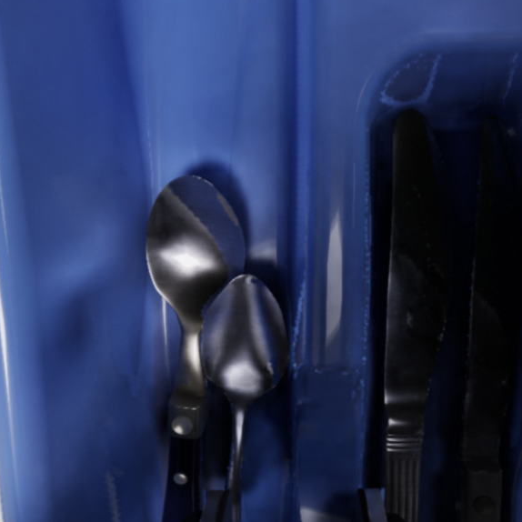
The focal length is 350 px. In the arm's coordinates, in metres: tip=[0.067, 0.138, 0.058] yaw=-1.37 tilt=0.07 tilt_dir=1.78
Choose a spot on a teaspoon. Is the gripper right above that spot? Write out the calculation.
Teaspoon: at (194, 217)
Spot straight below the gripper: (295, 491)
Error right in the image: about -0.029 m
Error up in the image: about 0.091 m
Image right, in the arm's axes = (cos(yaw), sin(yaw)) = (cos(-1.37), sin(-1.37)) = (0.199, -0.980)
Image up, in the arm's axes = (-sin(yaw), cos(yaw)) = (0.980, 0.199)
Move = error right * image right + error up * image up = -0.029 * (0.199, -0.980) + 0.091 * (0.980, 0.199) = (0.083, 0.047) m
New position = tip + move = (0.067, 0.138) + (0.083, 0.047) = (0.150, 0.185) m
Length of the move = sqrt(0.083^2 + 0.047^2) = 0.095 m
Lined up (within 0.02 m)? 0.095 >= 0.02, so no
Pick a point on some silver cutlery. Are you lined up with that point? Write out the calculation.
Silver cutlery: at (245, 315)
Spot straight below the gripper: (295, 491)
Error right in the image: about -0.014 m
Error up in the image: about 0.061 m
Image right, in the arm's axes = (cos(yaw), sin(yaw)) = (cos(-1.37), sin(-1.37)) = (0.199, -0.980)
Image up, in the arm's axes = (-sin(yaw), cos(yaw)) = (0.980, 0.199)
Move = error right * image right + error up * image up = -0.014 * (0.199, -0.980) + 0.061 * (0.980, 0.199) = (0.057, 0.026) m
New position = tip + move = (0.067, 0.138) + (0.057, 0.026) = (0.124, 0.164) m
Length of the move = sqrt(0.057^2 + 0.026^2) = 0.063 m
Lined up (within 0.02 m)? 0.063 >= 0.02, so no
